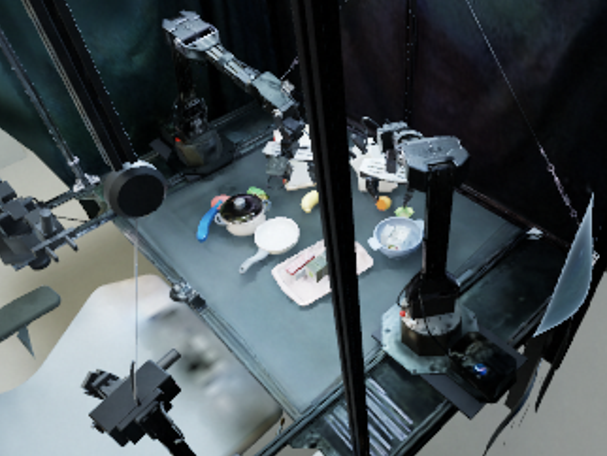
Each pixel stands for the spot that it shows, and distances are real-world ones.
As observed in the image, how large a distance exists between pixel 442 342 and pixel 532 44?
63.2cm

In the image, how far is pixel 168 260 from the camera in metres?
1.35

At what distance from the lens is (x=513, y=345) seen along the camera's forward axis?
3.317 ft

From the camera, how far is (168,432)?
66.0cm

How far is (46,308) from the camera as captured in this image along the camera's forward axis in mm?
1394

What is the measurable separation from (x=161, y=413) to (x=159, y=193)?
32.8cm

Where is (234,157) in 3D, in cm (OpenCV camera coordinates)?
(-20.5, -21.3, 160.6)

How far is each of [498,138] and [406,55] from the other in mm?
315

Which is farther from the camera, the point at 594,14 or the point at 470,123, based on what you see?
the point at 470,123

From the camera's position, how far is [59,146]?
148.6 centimetres

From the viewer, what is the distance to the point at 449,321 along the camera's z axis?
97.7 cm

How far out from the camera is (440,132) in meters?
1.37

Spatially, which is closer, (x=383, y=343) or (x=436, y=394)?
(x=436, y=394)

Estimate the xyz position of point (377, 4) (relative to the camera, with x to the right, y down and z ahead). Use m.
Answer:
(0.194, -0.565, 1.321)

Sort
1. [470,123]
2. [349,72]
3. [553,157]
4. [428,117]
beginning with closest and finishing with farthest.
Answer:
[553,157], [470,123], [428,117], [349,72]

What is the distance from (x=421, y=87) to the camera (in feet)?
4.40

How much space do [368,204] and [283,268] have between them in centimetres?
31.5
